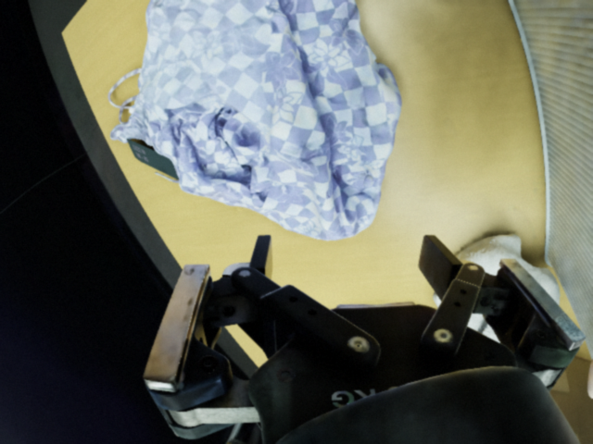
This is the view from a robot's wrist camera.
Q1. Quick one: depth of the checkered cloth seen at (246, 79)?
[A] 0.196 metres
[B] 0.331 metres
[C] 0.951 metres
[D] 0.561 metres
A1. A

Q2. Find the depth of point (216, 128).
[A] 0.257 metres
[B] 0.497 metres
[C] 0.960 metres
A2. A

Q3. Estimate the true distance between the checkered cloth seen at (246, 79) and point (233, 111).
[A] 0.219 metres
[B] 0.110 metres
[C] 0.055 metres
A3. C

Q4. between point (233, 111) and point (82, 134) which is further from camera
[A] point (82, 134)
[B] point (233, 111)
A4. A

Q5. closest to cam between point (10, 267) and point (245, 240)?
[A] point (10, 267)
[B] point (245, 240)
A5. B

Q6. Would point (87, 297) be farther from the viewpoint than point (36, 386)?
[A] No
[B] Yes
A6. B

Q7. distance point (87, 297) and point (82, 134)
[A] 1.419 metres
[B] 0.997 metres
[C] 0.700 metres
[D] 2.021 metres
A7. B

